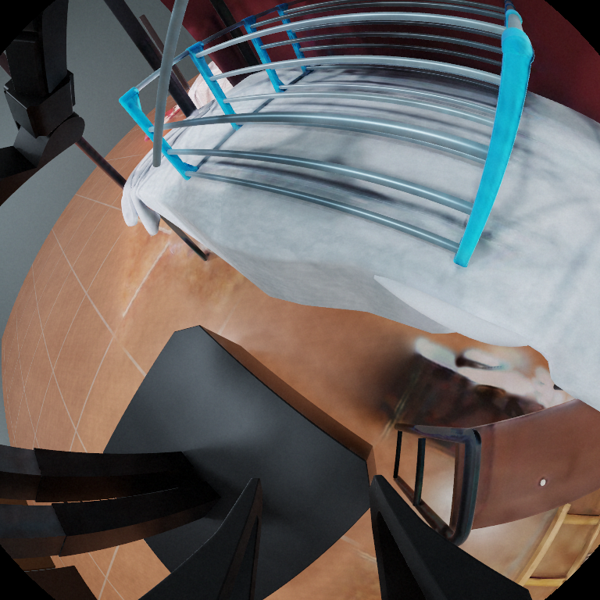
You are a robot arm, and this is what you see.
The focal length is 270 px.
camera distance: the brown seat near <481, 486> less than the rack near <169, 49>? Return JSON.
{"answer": false}
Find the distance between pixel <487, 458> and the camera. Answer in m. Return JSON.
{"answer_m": 0.249}
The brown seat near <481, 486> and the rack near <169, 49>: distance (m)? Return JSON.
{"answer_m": 0.622}
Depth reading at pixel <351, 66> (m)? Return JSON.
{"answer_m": 0.525}
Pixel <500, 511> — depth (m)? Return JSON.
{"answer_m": 0.208}
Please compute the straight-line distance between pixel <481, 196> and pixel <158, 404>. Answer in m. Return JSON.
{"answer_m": 0.731}
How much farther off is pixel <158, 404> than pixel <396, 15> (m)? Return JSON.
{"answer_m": 0.403}
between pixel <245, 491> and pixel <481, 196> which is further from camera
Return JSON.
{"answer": "pixel <481, 196>"}
